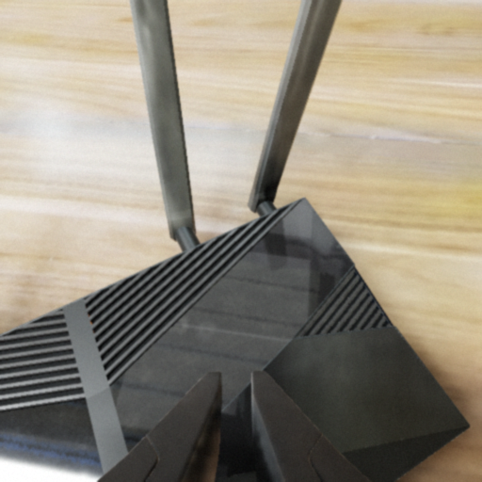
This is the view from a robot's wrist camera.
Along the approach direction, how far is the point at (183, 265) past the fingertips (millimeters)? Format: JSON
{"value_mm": 75}
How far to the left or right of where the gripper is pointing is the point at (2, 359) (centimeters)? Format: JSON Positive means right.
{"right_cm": -10.3}
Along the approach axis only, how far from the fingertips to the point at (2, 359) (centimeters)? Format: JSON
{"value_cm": 4.6}
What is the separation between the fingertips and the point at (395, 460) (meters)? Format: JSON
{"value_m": 0.083}
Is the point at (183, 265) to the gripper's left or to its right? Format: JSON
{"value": "left"}
